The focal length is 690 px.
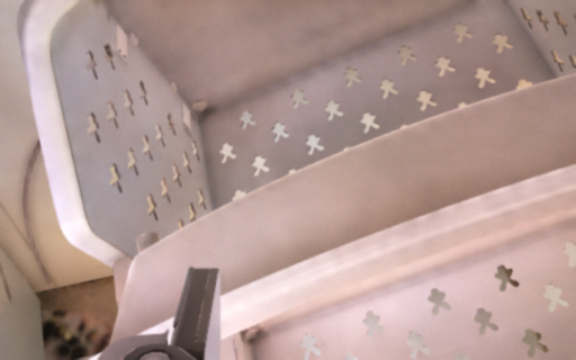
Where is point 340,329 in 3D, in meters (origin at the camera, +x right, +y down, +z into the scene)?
(0.040, 0.113, 0.523)

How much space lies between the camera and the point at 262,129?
0.621 meters

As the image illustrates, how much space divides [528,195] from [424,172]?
60 mm

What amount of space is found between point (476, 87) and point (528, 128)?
0.299 meters

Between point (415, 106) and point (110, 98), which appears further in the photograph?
point (415, 106)

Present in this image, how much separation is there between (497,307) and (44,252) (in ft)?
1.809

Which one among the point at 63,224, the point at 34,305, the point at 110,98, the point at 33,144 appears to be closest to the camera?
the point at 63,224

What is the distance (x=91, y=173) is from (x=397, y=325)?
25.0 cm

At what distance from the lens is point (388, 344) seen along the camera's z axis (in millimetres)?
509

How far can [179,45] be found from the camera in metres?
0.561

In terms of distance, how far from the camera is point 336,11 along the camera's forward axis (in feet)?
1.884

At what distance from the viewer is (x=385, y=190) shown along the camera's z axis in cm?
28.8

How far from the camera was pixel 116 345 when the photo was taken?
0.123 meters

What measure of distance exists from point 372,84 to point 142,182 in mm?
236

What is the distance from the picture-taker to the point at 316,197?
30.6 cm

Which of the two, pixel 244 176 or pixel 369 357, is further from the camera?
pixel 244 176

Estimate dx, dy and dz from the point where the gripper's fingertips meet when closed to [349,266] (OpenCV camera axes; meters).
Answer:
(-0.006, 0.005, 0.074)

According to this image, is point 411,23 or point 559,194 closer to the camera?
point 559,194

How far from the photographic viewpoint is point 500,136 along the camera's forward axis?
11.46 inches

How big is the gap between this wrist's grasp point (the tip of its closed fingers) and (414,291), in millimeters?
360

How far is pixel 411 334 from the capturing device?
0.920 metres

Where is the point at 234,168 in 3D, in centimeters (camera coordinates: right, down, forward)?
(-4.8, -1.1, 61.5)

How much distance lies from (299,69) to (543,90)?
33.5 cm

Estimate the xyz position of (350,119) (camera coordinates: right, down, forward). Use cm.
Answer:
(5.4, -5.2, 60.0)

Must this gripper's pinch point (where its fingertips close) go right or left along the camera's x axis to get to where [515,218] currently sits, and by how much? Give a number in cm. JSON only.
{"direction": "right", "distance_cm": 5.1}

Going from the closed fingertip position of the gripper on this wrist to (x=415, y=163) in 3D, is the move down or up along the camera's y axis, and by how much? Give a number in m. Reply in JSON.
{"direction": "up", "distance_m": 0.033}

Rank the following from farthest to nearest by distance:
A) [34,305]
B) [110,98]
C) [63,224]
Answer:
[34,305]
[110,98]
[63,224]
